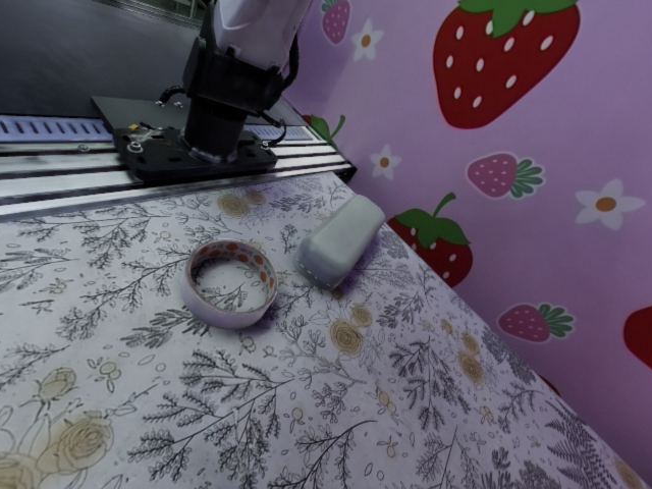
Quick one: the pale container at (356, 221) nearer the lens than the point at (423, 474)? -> No
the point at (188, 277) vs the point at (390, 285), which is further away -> The point at (390, 285) is the farther one.
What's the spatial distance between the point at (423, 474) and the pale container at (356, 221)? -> Somewhere around 268mm.
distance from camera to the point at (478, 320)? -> 463mm, roughly.
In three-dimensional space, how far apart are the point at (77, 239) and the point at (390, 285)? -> approx 348mm
